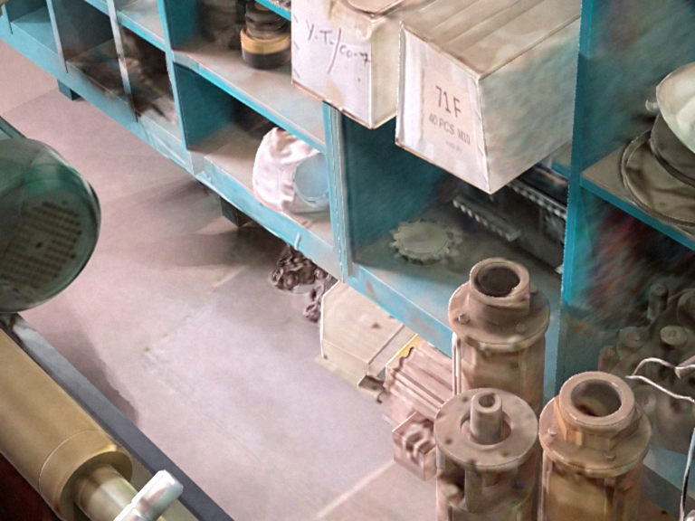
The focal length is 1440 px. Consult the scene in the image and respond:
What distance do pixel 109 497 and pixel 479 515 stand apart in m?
0.949

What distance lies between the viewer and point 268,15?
7.611 feet

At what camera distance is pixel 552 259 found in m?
2.279

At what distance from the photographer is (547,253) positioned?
228.3 centimetres

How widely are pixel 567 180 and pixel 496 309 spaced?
43.8 centimetres

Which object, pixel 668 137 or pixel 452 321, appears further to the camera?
pixel 452 321

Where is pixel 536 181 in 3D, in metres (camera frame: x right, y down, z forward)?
(0.292, -0.122, 2.231)

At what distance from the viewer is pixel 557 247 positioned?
225.2 centimetres

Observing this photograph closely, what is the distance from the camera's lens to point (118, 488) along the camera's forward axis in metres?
1.030

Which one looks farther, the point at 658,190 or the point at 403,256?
the point at 403,256

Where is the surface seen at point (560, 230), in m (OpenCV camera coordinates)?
(0.328, -0.047, 2.223)

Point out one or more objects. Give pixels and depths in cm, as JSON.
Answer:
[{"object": "toothed disc", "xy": [426, 251], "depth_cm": 230.3}, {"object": "pump", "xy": [491, 465], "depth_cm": 182.1}, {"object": "tool post lever", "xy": [152, 501], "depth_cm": 83.4}]

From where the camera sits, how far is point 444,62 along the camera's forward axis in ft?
5.525

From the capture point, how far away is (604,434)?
1.703m

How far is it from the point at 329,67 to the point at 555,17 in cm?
32.0

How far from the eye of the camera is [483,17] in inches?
68.03

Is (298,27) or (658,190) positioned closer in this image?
(658,190)

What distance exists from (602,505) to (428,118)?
0.520 meters
